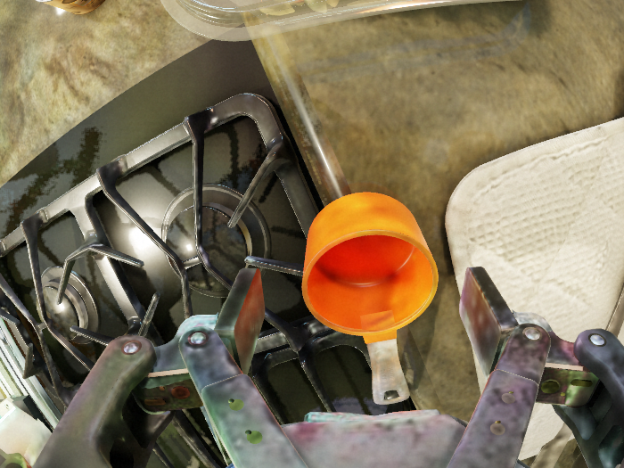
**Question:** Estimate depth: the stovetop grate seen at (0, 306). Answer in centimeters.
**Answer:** About 38.9 centimeters.

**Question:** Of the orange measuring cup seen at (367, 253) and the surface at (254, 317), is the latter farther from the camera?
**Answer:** No.

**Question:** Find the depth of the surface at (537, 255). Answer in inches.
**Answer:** About 6.4 inches.

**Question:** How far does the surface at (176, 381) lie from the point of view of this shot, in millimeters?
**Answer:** About 95 millimeters.

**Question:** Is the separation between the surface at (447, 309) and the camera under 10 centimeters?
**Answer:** No.

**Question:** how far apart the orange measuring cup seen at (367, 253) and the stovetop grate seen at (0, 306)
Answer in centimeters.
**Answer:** About 49.0 centimeters.

